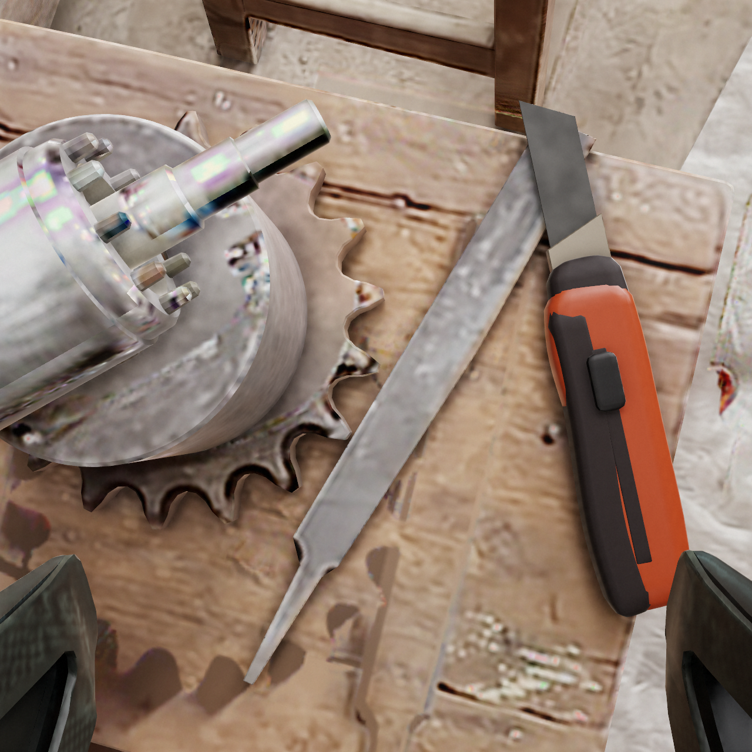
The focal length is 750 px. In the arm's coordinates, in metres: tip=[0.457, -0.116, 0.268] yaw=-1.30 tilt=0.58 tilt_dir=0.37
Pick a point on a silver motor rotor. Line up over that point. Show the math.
Silver motor rotor: at (82, 279)
Going straight down, the gripper lands at: (413, 480)
Error right in the image ≈ -0.066 m
Error up in the image ≈ 0.054 m
Image right, in the arm's axes = (cos(yaw), sin(yaw)) = (cos(-1.30), sin(-1.30)) = (0.267, -0.964)
Image up, in the arm's axes = (-sin(yaw), cos(yaw)) = (0.964, 0.267)
Move = error right * image right + error up * image up = -0.066 * (0.267, -0.964) + 0.054 * (0.964, 0.267) = (0.034, 0.078) m
Goal = tip + move = (0.457, -0.116) + (0.034, 0.078) = (0.491, -0.038) m
Distance to move = sqrt(0.034^2 + 0.078^2) = 0.085 m
Lined up before moving (within 0.02 m)? 0.085 >= 0.02, so no
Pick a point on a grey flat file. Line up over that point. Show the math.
Grey flat file: at (387, 435)
Going straight down, the gripper lands at: (413, 480)
Error right in the image ≈ -0.009 m
Error up in the image ≈ 0.017 m
Image right, in the arm's axes = (cos(yaw), sin(yaw)) = (cos(-1.30), sin(-1.30)) = (0.267, -0.964)
Image up, in the arm's axes = (-sin(yaw), cos(yaw)) = (0.964, 0.267)
Move = error right * image right + error up * image up = -0.009 * (0.267, -0.964) + 0.017 * (0.964, 0.267) = (0.014, 0.013) m
Goal = tip + move = (0.457, -0.116) + (0.014, 0.013) = (0.471, -0.103) m
Distance to move = sqrt(0.014^2 + 0.013^2) = 0.019 m
Lined up before moving (within 0.02 m)? 0.019 < 0.02, so yes
